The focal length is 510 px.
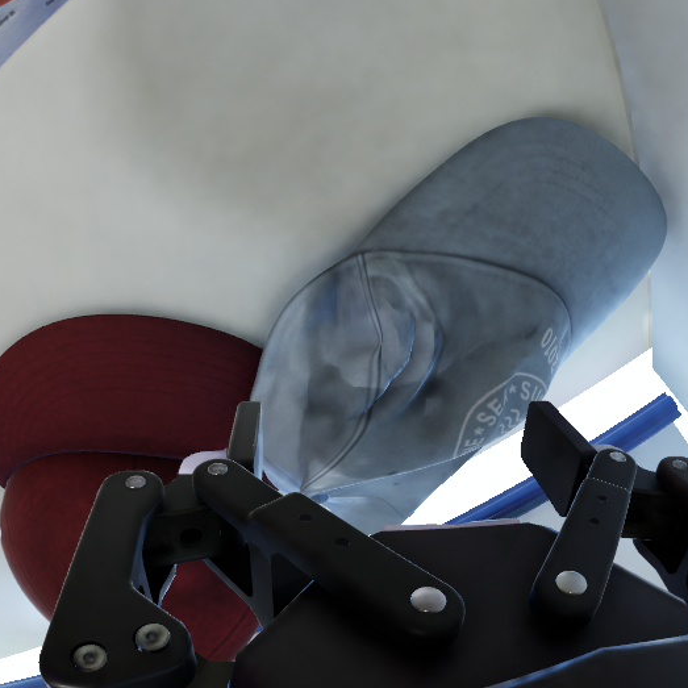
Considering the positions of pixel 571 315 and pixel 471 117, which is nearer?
pixel 471 117

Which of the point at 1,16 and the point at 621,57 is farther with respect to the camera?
the point at 1,16

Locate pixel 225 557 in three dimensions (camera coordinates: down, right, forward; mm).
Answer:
(50, -27, 109)

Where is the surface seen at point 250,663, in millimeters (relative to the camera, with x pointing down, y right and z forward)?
(46, -13, 62)

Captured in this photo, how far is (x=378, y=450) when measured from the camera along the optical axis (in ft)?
0.641

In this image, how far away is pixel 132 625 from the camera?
0.063m

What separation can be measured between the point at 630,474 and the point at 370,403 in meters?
0.105

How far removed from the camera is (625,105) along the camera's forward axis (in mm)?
199

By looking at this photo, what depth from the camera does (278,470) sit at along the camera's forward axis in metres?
0.234

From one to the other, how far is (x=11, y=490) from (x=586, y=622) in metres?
0.286

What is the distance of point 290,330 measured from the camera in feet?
0.710

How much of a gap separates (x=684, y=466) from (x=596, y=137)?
0.148 metres

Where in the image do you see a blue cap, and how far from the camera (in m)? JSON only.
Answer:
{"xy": [375, 366], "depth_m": 0.191}

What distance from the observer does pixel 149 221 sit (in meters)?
0.182

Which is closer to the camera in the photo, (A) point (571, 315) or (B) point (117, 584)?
(B) point (117, 584)

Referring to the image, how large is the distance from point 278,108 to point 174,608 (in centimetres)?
23.3

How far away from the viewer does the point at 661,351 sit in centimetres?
32.2

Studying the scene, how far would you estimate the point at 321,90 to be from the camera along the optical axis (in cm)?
16.8
